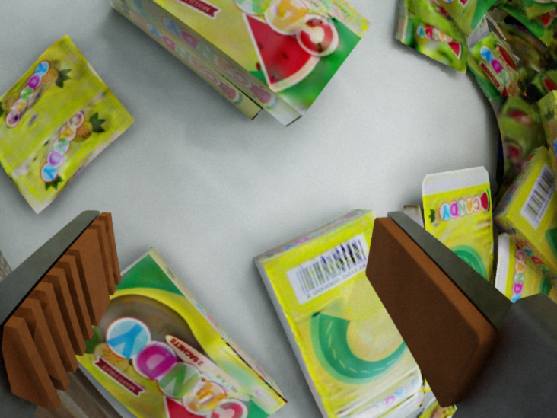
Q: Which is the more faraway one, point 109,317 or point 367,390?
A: point 367,390
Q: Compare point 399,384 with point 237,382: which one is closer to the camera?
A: point 237,382
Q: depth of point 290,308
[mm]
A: 140 mm
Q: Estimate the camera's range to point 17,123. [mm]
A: 117 mm
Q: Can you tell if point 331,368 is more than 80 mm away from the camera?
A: yep
